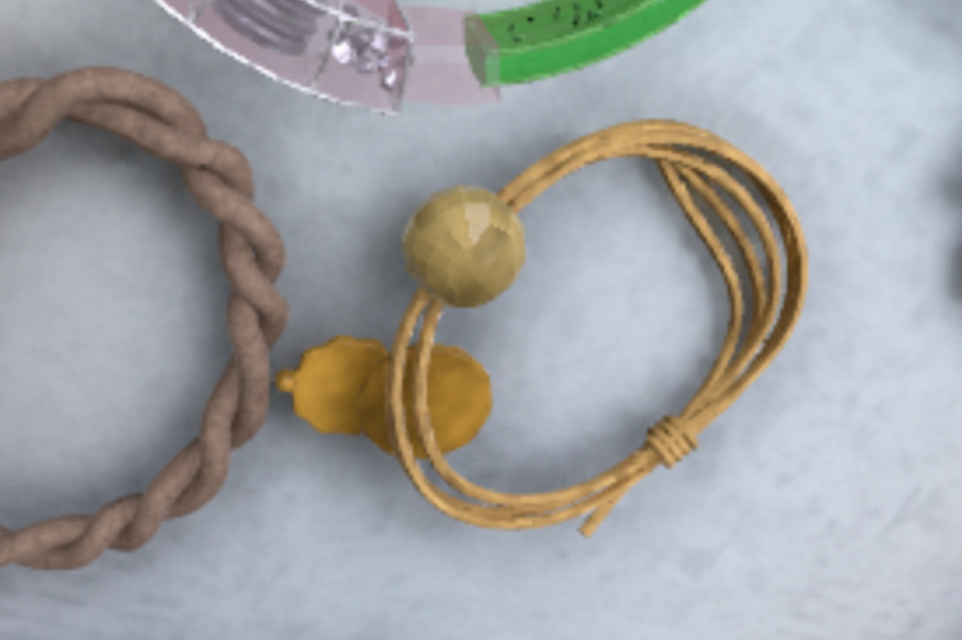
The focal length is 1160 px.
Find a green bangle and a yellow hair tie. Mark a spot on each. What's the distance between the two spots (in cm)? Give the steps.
Green bangle: at (439, 50), depth ~ 11.0 cm
Yellow hair tie: at (446, 253), depth ~ 12.1 cm
Gap in the image plane ~ 1.8 cm
Depth gap = 12.1 - 11.0 = 1.1 cm
Distance = sqrt(gap in the image plane**2 + depth gap**2) = sqrt(1.8**2 + 1.1**2) = 2.1 cm
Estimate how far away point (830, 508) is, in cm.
17.4
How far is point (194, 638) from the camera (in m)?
0.16
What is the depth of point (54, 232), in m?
0.13
